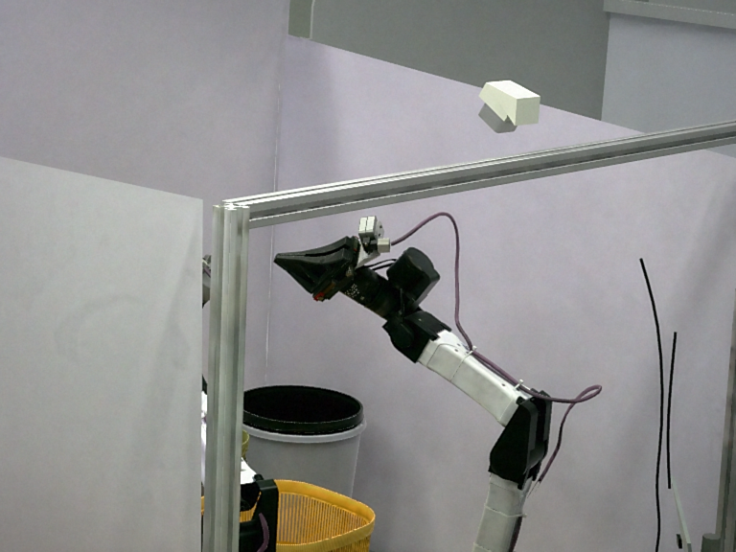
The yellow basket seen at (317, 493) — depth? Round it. 3.1 meters
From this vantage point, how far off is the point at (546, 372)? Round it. 3.4 meters
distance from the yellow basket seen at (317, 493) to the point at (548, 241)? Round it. 0.6 meters
